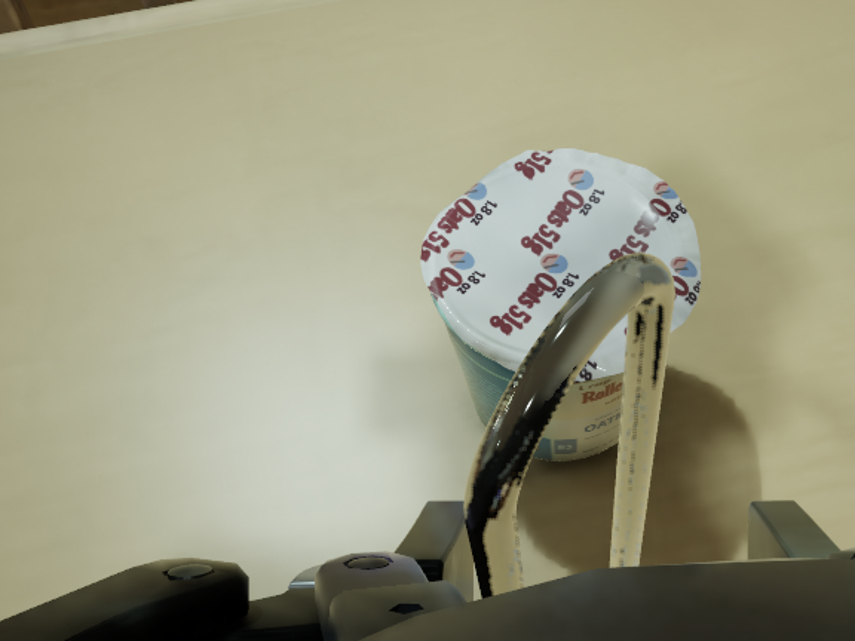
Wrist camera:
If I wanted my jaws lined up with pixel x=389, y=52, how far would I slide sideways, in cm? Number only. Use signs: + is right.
-9.5

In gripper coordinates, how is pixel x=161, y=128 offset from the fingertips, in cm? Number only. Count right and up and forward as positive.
[-20.1, 11.4, 34.9]

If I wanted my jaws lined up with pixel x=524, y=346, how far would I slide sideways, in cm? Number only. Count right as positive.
-1.9

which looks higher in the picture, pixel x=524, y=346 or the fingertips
pixel x=524, y=346

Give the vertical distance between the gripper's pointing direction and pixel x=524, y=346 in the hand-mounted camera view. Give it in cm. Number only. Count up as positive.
2.2

